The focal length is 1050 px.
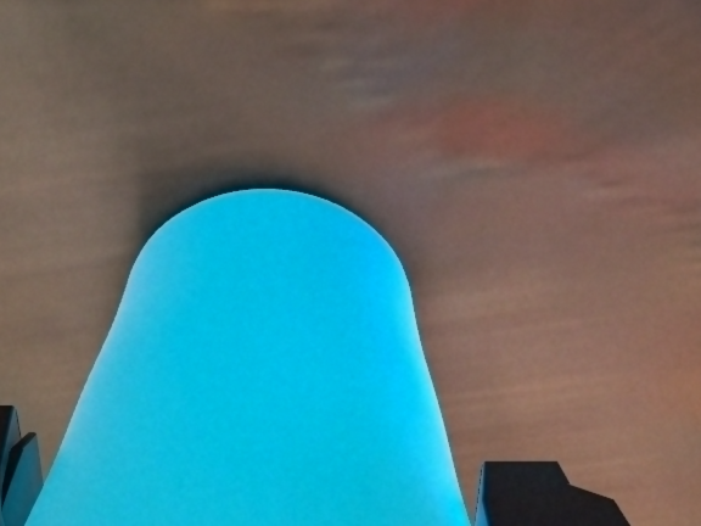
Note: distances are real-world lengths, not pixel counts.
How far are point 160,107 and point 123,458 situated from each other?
0.043m

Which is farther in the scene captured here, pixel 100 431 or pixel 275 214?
pixel 275 214

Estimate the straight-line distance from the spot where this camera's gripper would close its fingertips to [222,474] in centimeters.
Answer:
2.9

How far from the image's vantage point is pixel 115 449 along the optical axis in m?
0.078

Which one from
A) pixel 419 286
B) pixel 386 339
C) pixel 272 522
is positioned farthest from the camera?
pixel 419 286

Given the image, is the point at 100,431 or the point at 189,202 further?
the point at 189,202

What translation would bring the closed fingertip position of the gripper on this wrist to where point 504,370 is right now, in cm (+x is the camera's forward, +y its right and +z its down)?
(2.9, 2.8, -0.9)

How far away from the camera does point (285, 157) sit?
0.363 feet

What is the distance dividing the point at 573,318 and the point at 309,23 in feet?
0.159

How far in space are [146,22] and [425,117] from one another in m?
0.030

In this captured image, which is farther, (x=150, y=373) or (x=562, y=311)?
(x=562, y=311)

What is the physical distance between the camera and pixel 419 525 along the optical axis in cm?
7.5

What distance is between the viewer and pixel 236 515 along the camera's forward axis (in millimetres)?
69

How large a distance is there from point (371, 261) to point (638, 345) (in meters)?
0.040

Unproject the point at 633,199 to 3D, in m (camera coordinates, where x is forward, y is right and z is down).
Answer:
(0.114, 0.031, -0.007)

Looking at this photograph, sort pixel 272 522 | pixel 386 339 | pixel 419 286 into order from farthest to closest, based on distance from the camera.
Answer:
pixel 419 286, pixel 386 339, pixel 272 522

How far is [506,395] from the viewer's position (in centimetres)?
13.2

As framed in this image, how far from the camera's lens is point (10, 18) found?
100 mm

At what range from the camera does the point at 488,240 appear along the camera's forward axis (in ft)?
0.386

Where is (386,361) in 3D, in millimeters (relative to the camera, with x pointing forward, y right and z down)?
(91, 3, 9)

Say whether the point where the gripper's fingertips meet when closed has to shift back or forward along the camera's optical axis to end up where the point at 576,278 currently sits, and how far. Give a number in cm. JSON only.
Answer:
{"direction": "forward", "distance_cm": 2.1}

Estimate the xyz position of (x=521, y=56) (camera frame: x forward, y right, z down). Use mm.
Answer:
(104, 17, -20)

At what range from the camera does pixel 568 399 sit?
0.436ft

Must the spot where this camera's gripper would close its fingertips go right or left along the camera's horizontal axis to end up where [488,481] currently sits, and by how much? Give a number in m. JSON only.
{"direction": "right", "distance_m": 0.021}

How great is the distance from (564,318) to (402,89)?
36 mm

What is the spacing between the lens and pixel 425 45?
0.338 ft

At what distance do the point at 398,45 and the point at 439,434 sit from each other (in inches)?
1.50
